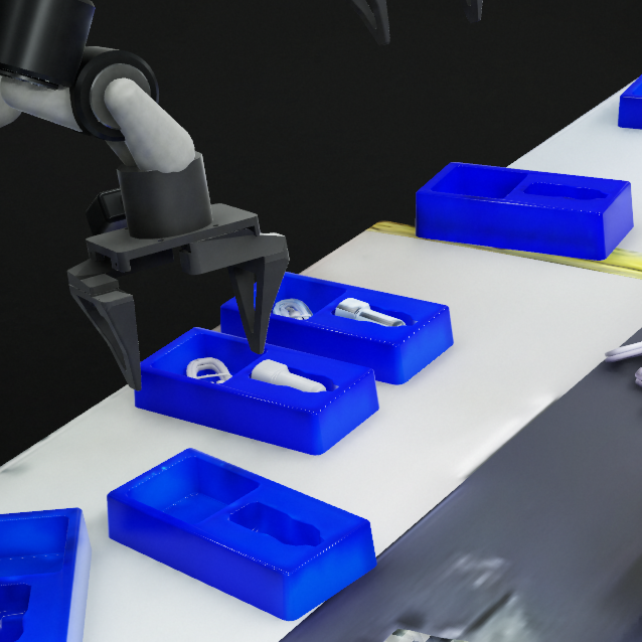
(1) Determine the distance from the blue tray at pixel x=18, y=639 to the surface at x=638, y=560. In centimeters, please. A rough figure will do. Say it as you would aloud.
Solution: thirty-eight centimetres
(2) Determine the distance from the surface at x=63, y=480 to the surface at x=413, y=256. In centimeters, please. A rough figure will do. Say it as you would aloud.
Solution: forty-three centimetres
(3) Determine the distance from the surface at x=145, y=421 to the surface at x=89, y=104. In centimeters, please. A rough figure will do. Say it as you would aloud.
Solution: twenty-seven centimetres
